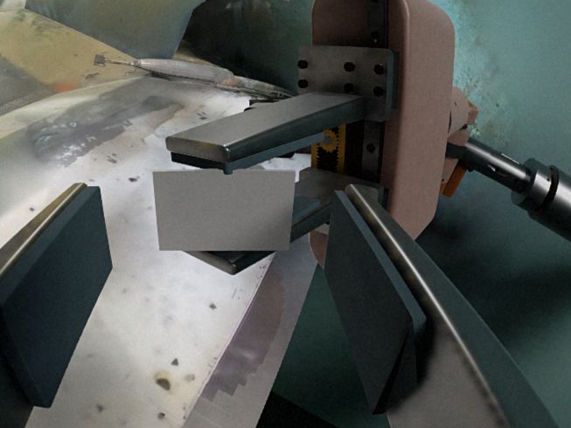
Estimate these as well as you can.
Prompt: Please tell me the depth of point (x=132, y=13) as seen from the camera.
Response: 40.5 cm

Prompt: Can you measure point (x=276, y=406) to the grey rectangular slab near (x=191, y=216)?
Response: 105.5 cm

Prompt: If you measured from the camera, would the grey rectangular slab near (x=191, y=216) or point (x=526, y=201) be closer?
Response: The grey rectangular slab near (x=191, y=216)

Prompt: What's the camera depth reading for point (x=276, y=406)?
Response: 98.0 cm

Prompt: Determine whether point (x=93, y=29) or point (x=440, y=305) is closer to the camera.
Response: Point (x=440, y=305)

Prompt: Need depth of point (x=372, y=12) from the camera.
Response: 12.4 cm

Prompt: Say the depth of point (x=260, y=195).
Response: 8.7 cm

